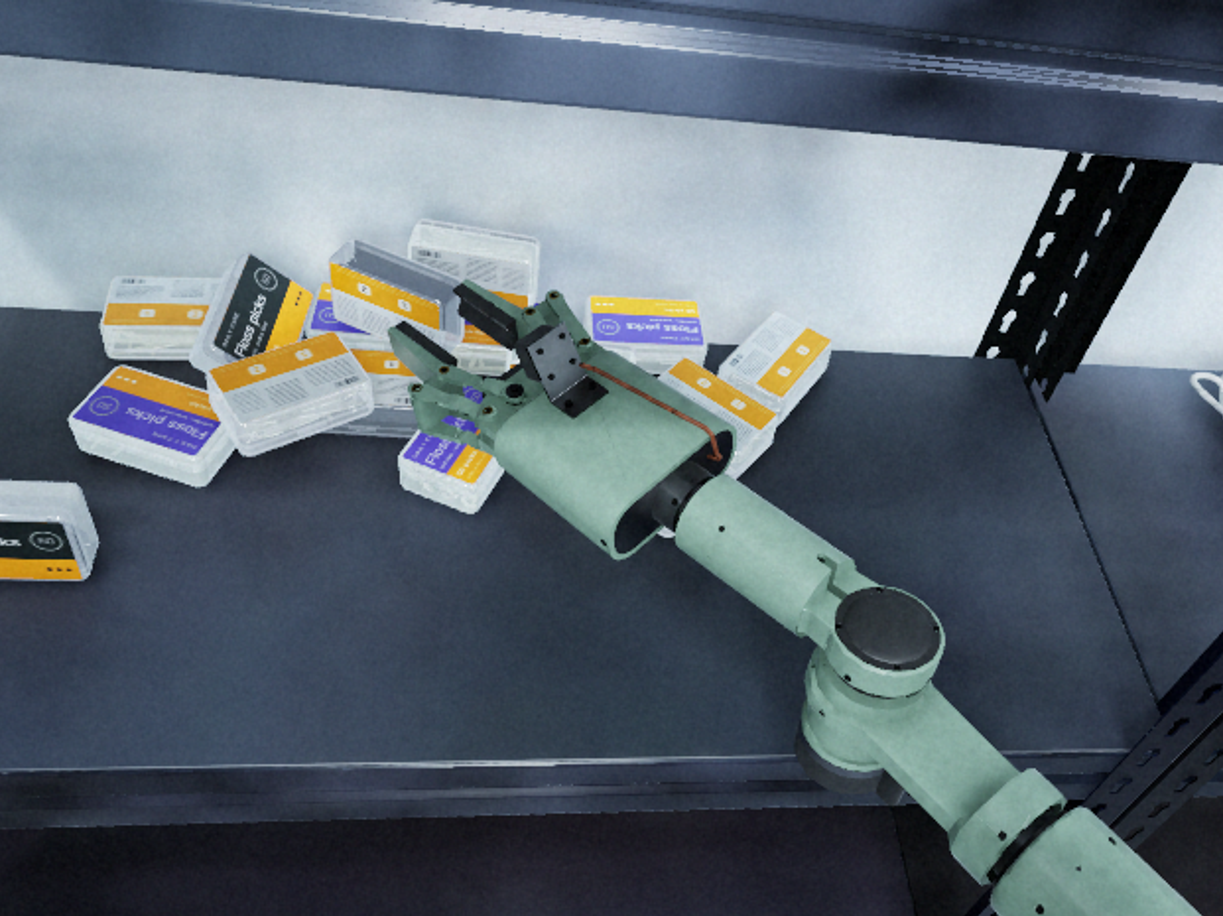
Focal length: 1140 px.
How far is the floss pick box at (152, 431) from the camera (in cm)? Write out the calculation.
True span ≈ 6.2 cm
Edges: (141, 468), (169, 378)
Span in pixels = sqrt((169 - 141)^2 + (468 - 378)^2) = 94 px
Distance from the camera = focal length * true span / span in pixels = 1140 * 6.2 / 94 = 75.2 cm
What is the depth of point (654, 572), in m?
0.727
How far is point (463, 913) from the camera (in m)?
1.033
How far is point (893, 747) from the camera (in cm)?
53.9
